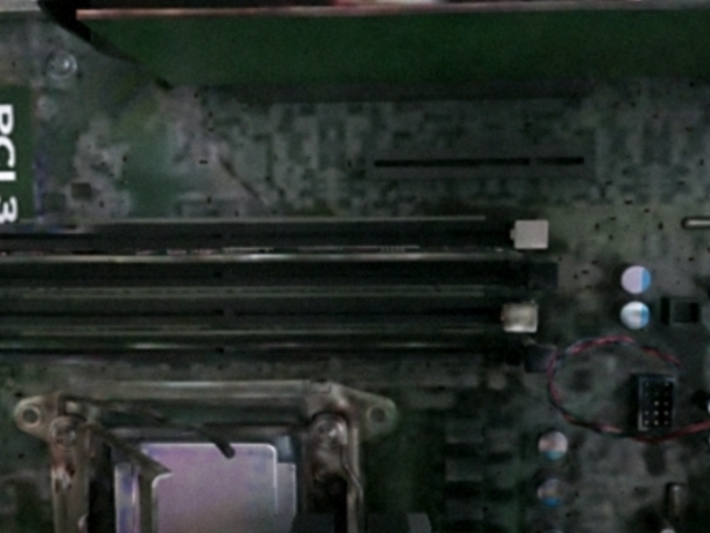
> I want to know how far point (346, 289) is from point (422, 117). (in millimetres)
49
> Find the distance between point (470, 154) and the camera. (in millimetres)
188
> Say how much deeper point (422, 117) sits than point (548, 67). (in millimetres)
28
> Point (346, 289) is how far from the camera? (in millimetres)
202
> Depth estimate for point (491, 31), please. (in millimetres)
139
> distance from camera to point (179, 62)? (in millimetres)
163
> how far away is point (31, 515) from the camera in this shot
(in millimetres)
209
> distance from point (470, 154) to point (31, 515)? (in millimetres)
155
